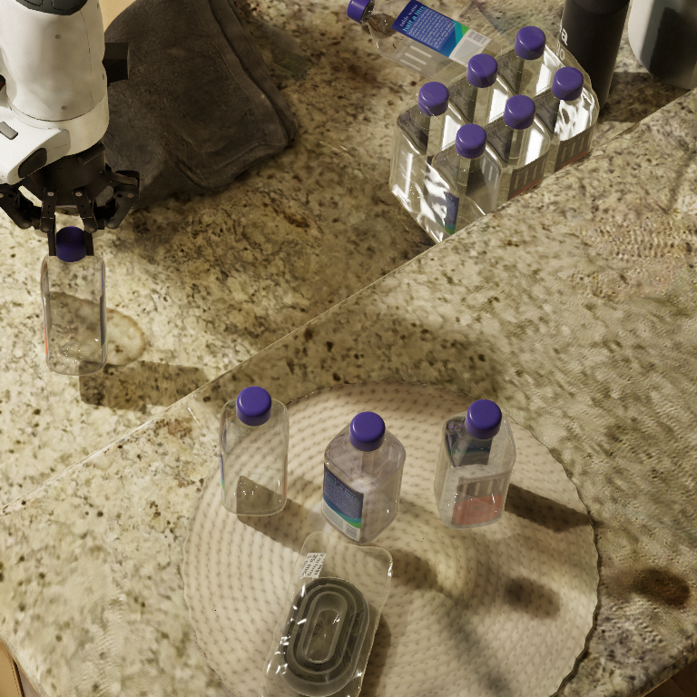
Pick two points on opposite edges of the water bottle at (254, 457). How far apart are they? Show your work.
True span ≈ 5.9 cm
Edge pixels: (220, 457), (287, 457)
Span in the image = 287 − 220 = 67 px
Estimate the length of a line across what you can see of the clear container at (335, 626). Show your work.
True span ≈ 8.4 cm
Edge pixels: (283, 611), (373, 637)
Span in the image = √((373 − 283)² + (637 − 611)²) = 94 px
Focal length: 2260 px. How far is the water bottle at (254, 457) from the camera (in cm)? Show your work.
Distance from the camera = focal length × true span / span in the image = 2260 × 5.9 / 67 = 199.0 cm
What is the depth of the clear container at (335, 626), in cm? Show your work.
Distance from the camera = focal length × true span / span in the image = 2260 × 8.4 / 94 = 202.0 cm
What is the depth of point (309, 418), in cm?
214.6
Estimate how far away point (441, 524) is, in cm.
209.7
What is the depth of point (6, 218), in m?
2.38
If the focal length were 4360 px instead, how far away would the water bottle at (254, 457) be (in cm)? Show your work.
Distance from the camera = focal length × true span / span in the image = 4360 × 5.9 / 67 = 383.9 cm
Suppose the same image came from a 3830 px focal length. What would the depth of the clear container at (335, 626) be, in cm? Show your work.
Distance from the camera = focal length × true span / span in the image = 3830 × 8.4 / 94 = 342.3 cm
